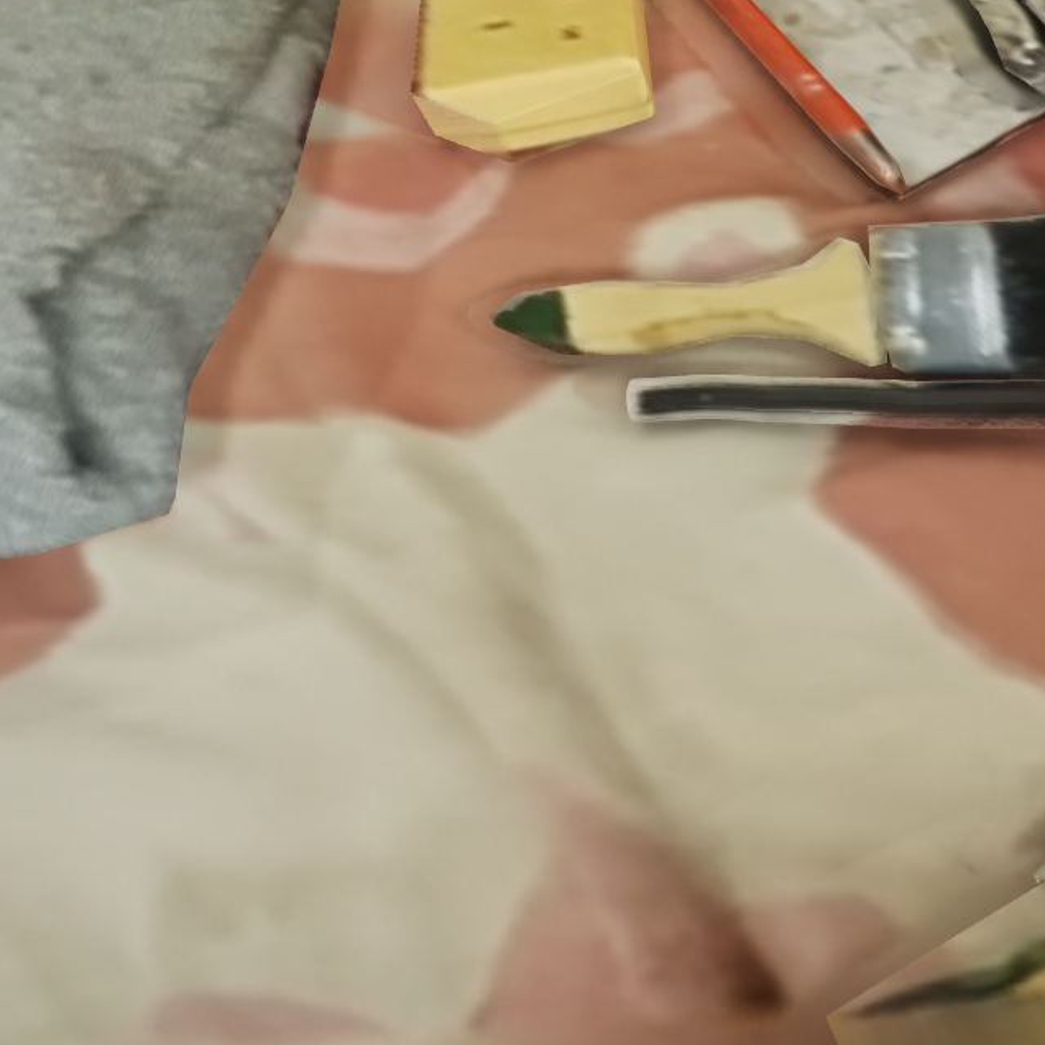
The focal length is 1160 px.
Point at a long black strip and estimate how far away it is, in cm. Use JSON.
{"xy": [750, 398], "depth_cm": 30.3}
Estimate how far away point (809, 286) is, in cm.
31.4
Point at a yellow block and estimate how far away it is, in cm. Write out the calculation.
Pixel: (547, 68)
Opposite edges: (412, 67), (647, 46)
Span in the image = sqrt((647 - 412)^2 + (67 - 46)^2) = 236 px
True span: about 8.1 cm
Distance from the camera = focal length * true span / span in the image = 1160 * 8.1 / 236 = 39.8 cm
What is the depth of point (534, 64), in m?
0.374
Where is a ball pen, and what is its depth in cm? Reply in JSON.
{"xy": [735, 4], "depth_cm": 36.9}
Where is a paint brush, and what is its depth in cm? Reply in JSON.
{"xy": [983, 326], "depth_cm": 29.0}
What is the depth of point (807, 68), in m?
0.348
